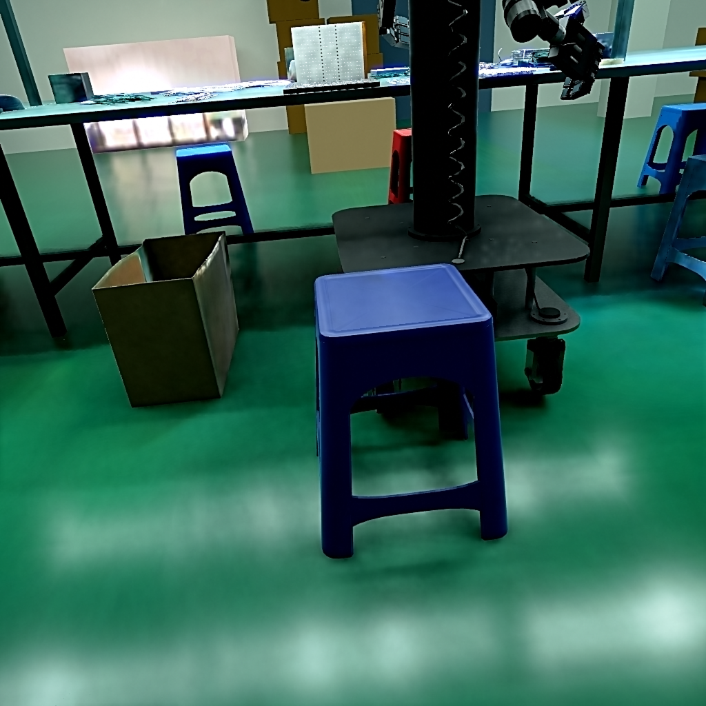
please estimate depth for the brown cardboard box at (190, 347)
Answer in centimetres. Leave out the unit.
148
Which one is closer to the lens, the spot at pixel (437, 130) or the green strips at (122, 99), in this image?
spot at pixel (437, 130)
Between the spot at pixel (278, 361) and the dark glossy box at (73, 83), which is at greater depth?
dark glossy box at (73, 83)
please estimate depth for the spot at pixel (572, 358)
Answer in centimetres. Leave out the unit.
162
Could you estimate how far the blue plastic stool at (691, 172) is from the camera in centimetres? Leave out the unit.
186
